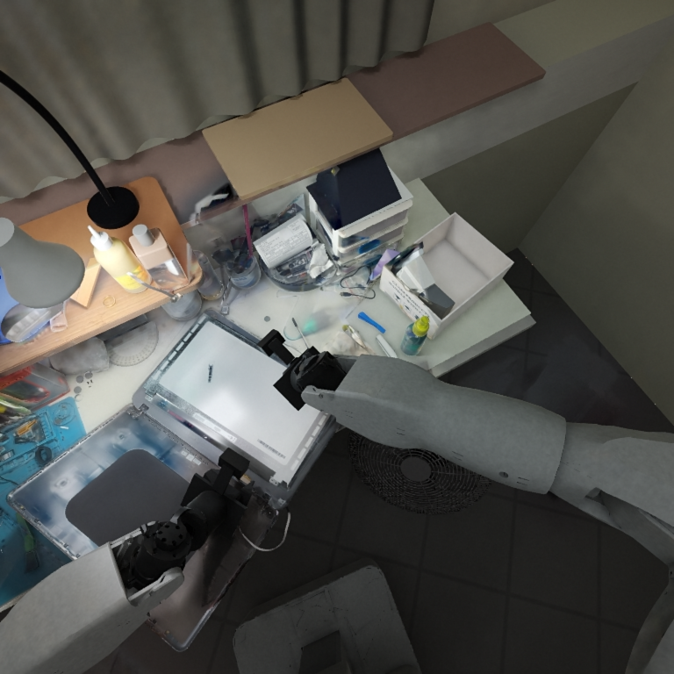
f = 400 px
1. Determine whether the white angular box located at (414,281) or the fan located at (408,462) is closer to the camera.
The white angular box
2. Determine whether the open white box located at (466,260) or the point at (341,461) is closer to the camera.
The open white box located at (466,260)
3. Determine whether the point at (343,636) or the point at (445,328) is closer to the camera.
The point at (445,328)
4. Determine whether the point at (133,410) or the point at (341,530) is closer to the camera.
The point at (133,410)
5. Determine whether the point at (626,511) or the point at (637,570) is closer to the camera.
The point at (626,511)
6. Judging from the image, how far is the open white box located at (466,260) from the fan located at (408,462)? [centimetres]
Around 66.9 cm
7. Roughly how far is the point at (637,570) from the white angular box located at (414,281) in the actual scene? [centimetres]
Around 153.1 cm
